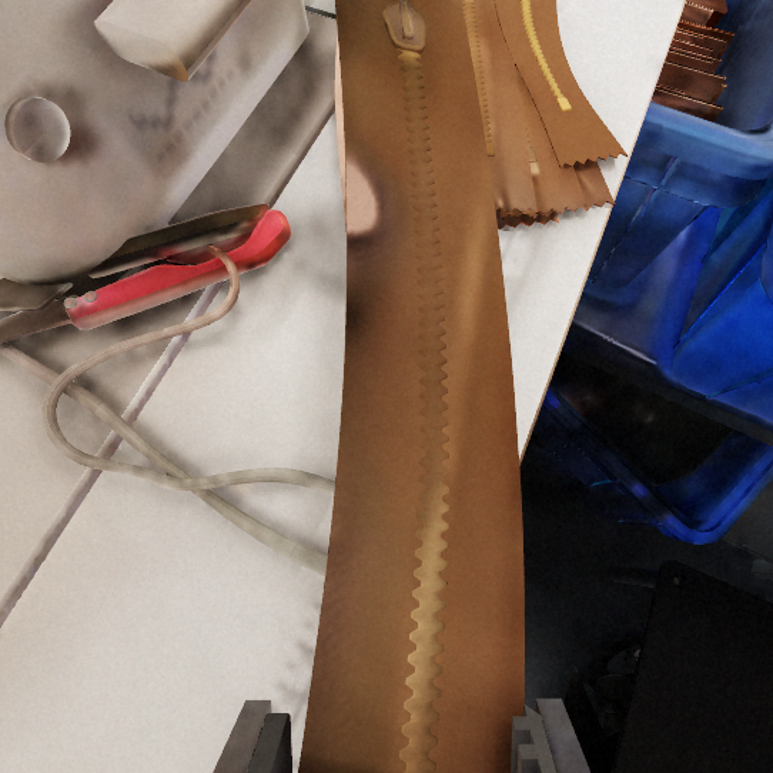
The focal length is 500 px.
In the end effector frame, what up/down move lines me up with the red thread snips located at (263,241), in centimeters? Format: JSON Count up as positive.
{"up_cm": 7.6}

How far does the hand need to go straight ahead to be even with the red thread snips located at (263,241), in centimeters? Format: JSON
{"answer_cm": 10.5}

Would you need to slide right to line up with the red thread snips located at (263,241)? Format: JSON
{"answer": false}

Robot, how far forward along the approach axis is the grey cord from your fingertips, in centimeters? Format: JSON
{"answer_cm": 6.0}

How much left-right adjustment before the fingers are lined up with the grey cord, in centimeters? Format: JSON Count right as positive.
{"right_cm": -2.6}

